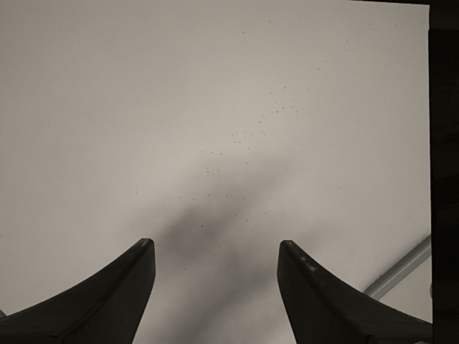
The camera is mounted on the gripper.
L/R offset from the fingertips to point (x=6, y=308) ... Left by 20.6 centimeters.
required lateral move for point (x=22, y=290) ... Left.
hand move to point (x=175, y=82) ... Left by 4.2 centimeters / up by 8.8 centimeters / forward by 15.7 centimeters.
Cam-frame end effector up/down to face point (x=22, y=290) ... Down.
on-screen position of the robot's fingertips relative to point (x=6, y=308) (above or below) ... Above.
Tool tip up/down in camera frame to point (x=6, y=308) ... Down.
